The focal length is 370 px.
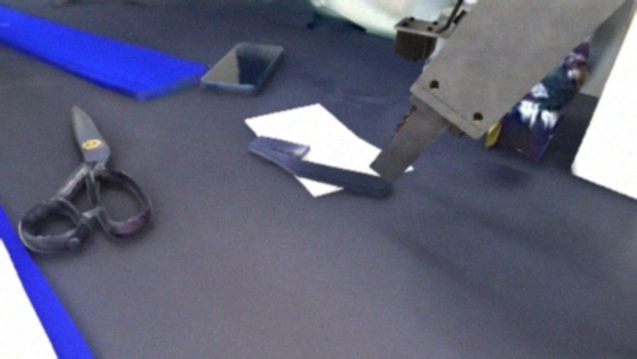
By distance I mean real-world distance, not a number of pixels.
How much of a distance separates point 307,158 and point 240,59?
26.4cm

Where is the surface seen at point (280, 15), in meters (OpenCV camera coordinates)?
(-0.078, -0.338, 0.762)

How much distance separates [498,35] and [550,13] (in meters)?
0.02

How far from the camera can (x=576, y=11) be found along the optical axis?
0.472ft

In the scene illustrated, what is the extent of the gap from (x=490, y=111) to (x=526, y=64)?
0.085 feet

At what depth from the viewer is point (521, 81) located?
0.543 feet

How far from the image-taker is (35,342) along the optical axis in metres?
0.21

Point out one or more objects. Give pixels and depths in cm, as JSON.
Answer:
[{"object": "black scissors", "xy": [97, 158], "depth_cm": 33.8}, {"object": "long blue strip", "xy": [39, 291], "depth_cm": 23.9}, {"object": "black phone", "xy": [248, 79], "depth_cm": 49.4}]

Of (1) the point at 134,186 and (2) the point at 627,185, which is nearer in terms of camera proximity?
(1) the point at 134,186

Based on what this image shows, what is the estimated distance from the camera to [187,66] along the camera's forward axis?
0.53 metres

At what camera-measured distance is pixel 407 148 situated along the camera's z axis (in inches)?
10.08

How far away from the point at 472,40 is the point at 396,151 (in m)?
0.11

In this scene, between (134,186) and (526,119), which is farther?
(526,119)

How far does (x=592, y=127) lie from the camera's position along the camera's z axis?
339 mm

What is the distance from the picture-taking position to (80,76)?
50.3 cm

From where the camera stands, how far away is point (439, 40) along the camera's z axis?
0.42 m

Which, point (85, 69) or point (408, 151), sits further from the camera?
point (85, 69)

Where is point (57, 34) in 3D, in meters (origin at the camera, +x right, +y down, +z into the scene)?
(-0.440, -0.244, 0.621)
